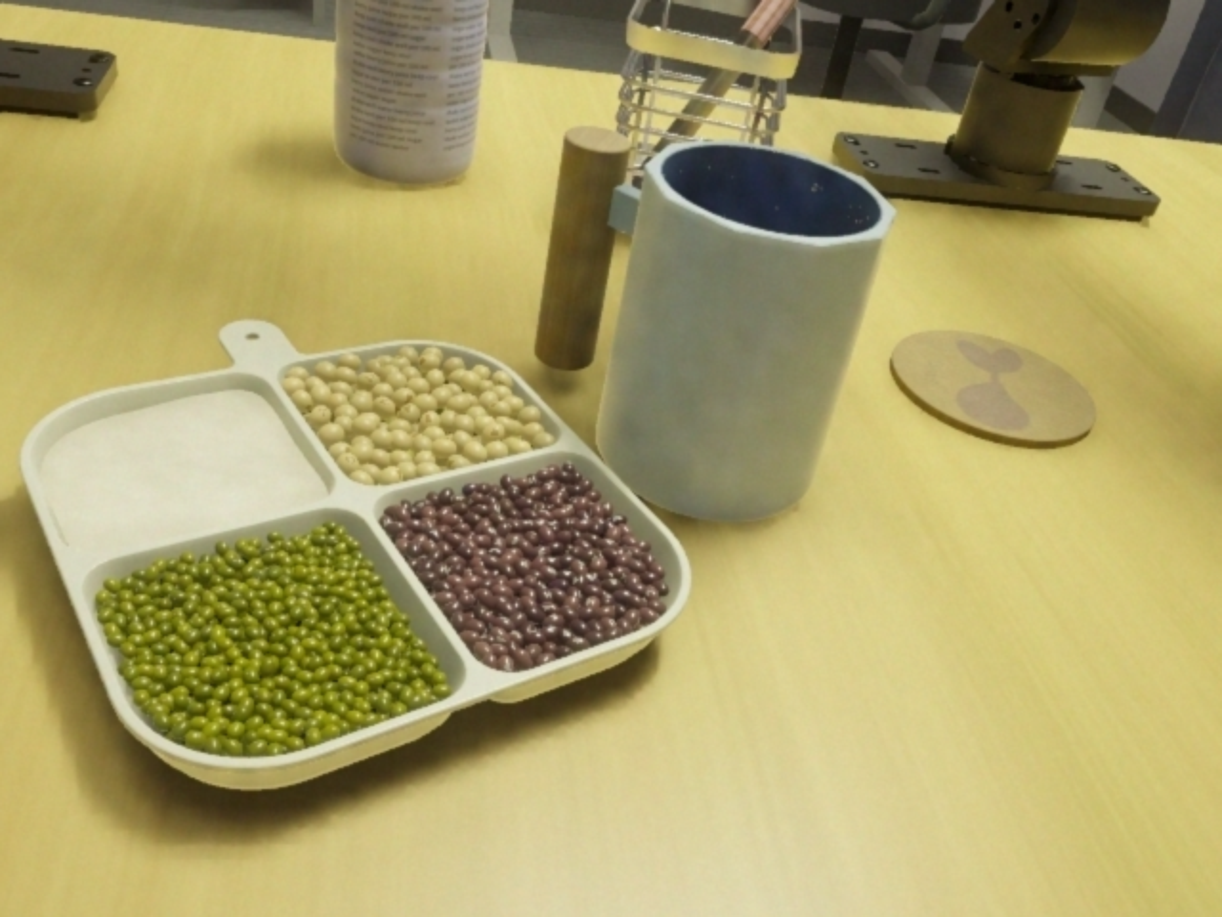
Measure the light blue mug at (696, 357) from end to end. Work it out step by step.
Actual span ~ 13.0 cm
Edge pixels: (669, 509), (736, 139)
Span in pixels = sqrt((736 - 669)**2 + (509 - 139)**2) = 376 px
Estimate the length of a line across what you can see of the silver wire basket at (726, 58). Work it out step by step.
Actual span ~ 8.1 cm
Edge pixels: (618, 92), (786, 92)
Span in pixels = 786 - 618 = 168 px
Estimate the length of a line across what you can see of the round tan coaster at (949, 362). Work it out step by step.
Actual span ~ 8.9 cm
Edge pixels: (891, 356), (1093, 423)
Span in pixels = sqrt((1093 - 891)**2 + (423 - 356)**2) = 213 px
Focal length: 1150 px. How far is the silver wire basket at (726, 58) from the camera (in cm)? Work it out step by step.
Depth = focal length * actual span / span in pixels = 1150 * 8.1 / 168 = 55.4 cm
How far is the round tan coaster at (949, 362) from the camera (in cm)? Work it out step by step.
Depth = focal length * actual span / span in pixels = 1150 * 8.9 / 213 = 48.1 cm
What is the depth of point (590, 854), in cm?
28.0
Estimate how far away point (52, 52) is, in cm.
61.7
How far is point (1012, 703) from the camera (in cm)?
34.7
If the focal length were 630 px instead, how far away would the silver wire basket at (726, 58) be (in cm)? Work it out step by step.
Depth = focal length * actual span / span in pixels = 630 * 8.1 / 168 = 30.4 cm
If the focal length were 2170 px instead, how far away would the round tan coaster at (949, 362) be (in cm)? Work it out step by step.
Depth = focal length * actual span / span in pixels = 2170 * 8.9 / 213 = 90.7 cm
